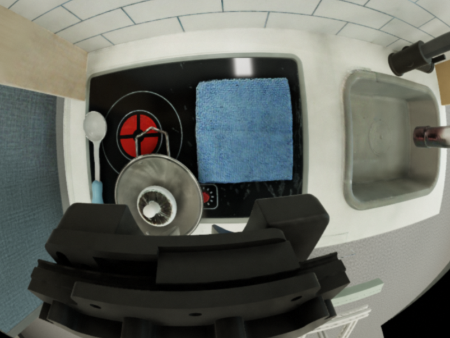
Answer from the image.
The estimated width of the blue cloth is 10.2 cm.
